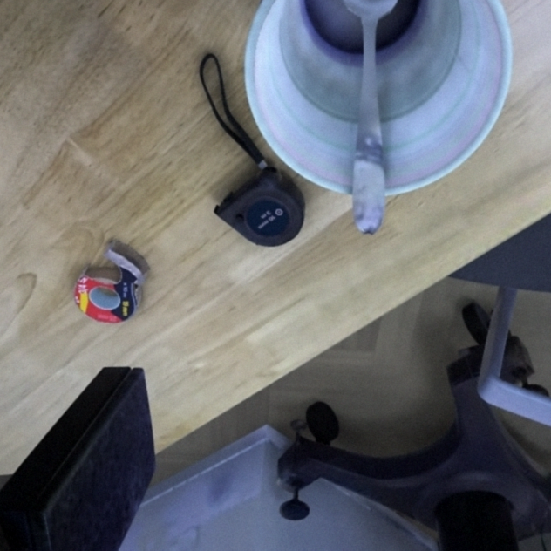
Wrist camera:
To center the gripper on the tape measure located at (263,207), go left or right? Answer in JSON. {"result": "left"}
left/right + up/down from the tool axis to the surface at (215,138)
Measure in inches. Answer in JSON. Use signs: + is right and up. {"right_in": -4, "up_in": 1}
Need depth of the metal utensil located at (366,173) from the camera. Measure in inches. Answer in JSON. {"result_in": 9}
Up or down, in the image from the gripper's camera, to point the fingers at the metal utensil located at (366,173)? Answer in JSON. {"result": "up"}
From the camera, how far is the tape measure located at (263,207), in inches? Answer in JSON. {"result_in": 19}
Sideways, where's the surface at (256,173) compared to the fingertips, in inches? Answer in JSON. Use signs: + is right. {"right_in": -3}
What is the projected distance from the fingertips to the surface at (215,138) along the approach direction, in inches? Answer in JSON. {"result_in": 15}
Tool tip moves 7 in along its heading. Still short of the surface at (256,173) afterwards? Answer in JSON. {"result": true}
